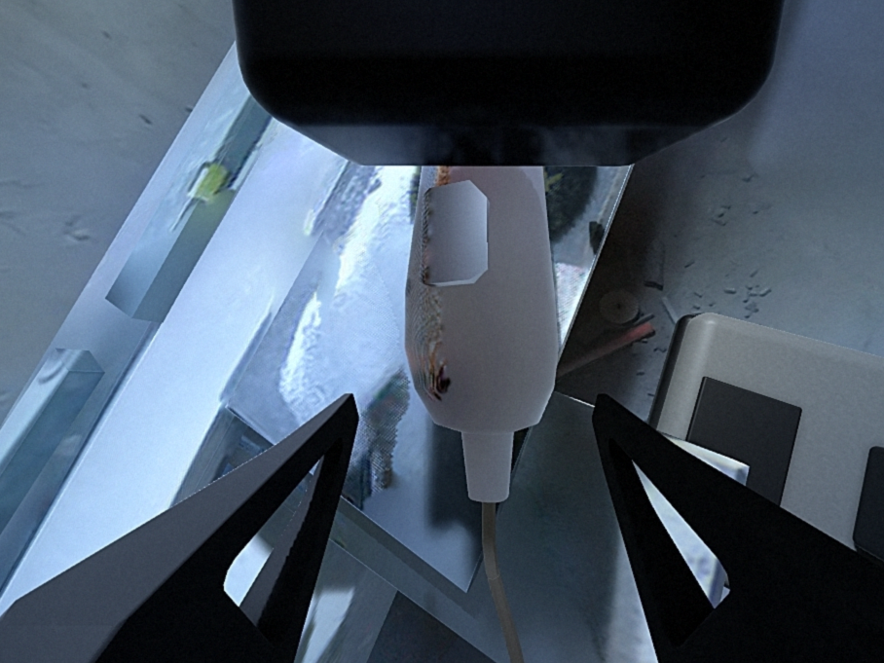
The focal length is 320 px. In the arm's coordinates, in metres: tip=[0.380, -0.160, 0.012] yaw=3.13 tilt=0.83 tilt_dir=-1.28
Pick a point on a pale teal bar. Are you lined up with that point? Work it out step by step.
Pale teal bar: pixel (163, 252)
Spot straight below the gripper: (503, 400)
Offset right in the image ≈ -0.283 m
Offset up in the image ≈ 0.116 m
Image right, in the arm's axes = (cos(yaw), sin(yaw)) = (cos(3.13), sin(3.13)) = (-1.000, 0.012)
Image up, in the arm's axes = (-sin(yaw), cos(yaw)) = (-0.012, -1.000)
Move = offset right × image right + offset up × image up = -0.283 × (-1.000, 0.012) + 0.116 × (-0.012, -1.000) = (0.282, -0.119) m
Target = tip + move = (0.380, -0.160) + (0.282, -0.119) = (0.662, -0.279) m
Distance to move = √(0.282² + (-0.119)²) = 0.306 m
Lined up (within 0.02 m)? 0.306 ≥ 0.02, so no
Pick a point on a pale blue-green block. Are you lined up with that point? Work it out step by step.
Pale blue-green block: pixel (2, 476)
Spot straight below the gripper: (503, 400)
Offset right in the image ≈ -0.408 m
Offset up in the image ≈ -0.060 m
Image right, in the arm's axes = (cos(yaw), sin(yaw)) = (cos(3.13), sin(3.13)) = (-1.000, 0.012)
Image up, in the arm's axes = (-sin(yaw), cos(yaw)) = (-0.012, -1.000)
Move = offset right × image right + offset up × image up = -0.408 × (-1.000, 0.012) + (-0.060) × (-0.012, -1.000) = (0.409, 0.055) m
Target = tip + move = (0.380, -0.160) + (0.409, 0.055) = (0.789, -0.105) m
Distance to move = √(0.409² + 0.055²) = 0.413 m
Lined up (within 0.02 m)? 0.413 ≥ 0.02, so no
